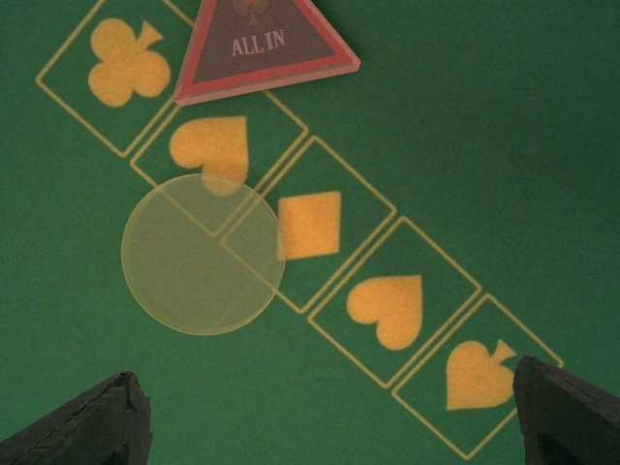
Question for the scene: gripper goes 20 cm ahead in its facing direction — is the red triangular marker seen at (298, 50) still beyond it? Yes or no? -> No.
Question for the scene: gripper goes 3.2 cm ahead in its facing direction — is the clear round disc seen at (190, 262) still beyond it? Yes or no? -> Yes.
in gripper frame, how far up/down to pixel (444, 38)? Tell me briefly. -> Go 6.5 cm up.
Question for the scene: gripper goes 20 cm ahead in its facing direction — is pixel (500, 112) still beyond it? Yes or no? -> No.
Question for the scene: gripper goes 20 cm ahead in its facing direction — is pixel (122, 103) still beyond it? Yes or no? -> No.
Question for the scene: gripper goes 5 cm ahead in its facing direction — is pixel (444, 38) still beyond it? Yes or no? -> Yes.
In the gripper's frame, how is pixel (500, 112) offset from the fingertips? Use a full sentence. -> Move the gripper 6.5 cm right, 4.0 cm up and 10.1 cm forward.
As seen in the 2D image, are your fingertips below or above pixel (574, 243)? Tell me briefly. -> In the 2D image, the fingertips are below pixel (574, 243).
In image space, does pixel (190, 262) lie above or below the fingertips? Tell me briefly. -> Pixel (190, 262) appears above the fingertips in the picture.
